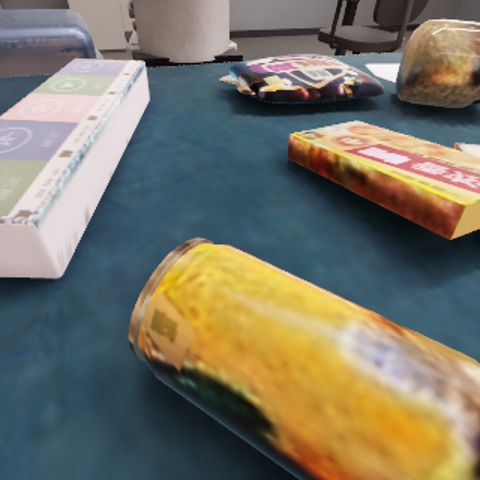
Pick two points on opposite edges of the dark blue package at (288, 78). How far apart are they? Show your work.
Actual span ≈ 18.8 cm
Opposite edges: (219, 78), (375, 78)
Apparent span = 375 - 219 = 156 px
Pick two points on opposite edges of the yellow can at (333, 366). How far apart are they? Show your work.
Actual span ≈ 5.3 cm
Opposite edges: (286, 469), (361, 307)
Apparent span = sqrt((361 - 286)^2 + (469 - 307)^2) = 179 px
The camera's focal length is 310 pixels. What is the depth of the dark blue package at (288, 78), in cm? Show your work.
Distance from the camera = focal length * actual span / apparent span = 310 * 18.8 / 156 = 37.4 cm
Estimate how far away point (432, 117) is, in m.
0.37
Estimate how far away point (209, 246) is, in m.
0.12
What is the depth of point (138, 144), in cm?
29.4
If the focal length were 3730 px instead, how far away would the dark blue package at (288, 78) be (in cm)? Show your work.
Distance from the camera = focal length * actual span / apparent span = 3730 * 18.8 / 156 = 449.5 cm
